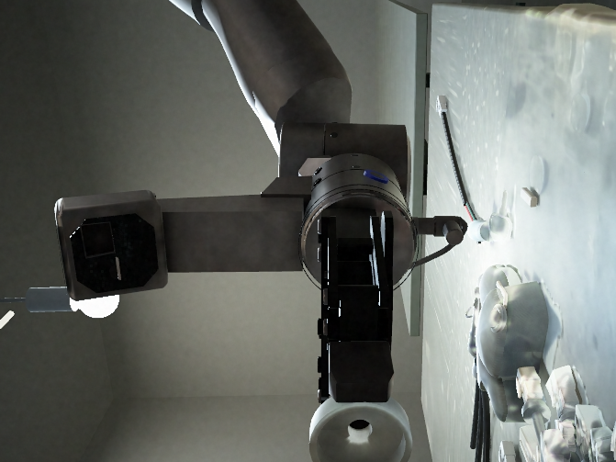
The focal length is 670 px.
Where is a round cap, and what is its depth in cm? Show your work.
Pixel: (358, 448)
Edge pixels: (309, 442), (412, 442)
Apparent size = 412 - 309 = 103 px
Real size ≈ 2.9 cm
Depth = focal length · real size / apparent size = 670 · 2.9 / 103 = 18.9 cm
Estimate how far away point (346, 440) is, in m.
0.198
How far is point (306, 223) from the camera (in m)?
0.328
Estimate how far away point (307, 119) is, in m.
0.458
